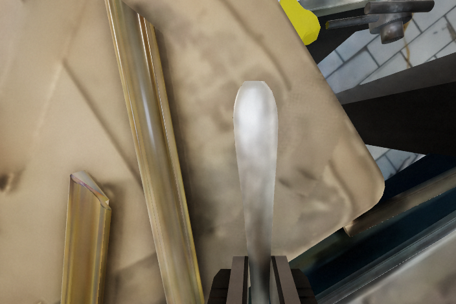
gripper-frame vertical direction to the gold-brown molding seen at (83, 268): Down.
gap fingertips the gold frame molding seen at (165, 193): 8.3 cm.
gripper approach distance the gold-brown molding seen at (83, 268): 5.3 cm.
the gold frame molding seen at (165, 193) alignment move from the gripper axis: 5.9 cm left; 2.2 cm up.
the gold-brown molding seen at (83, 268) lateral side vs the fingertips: Left.
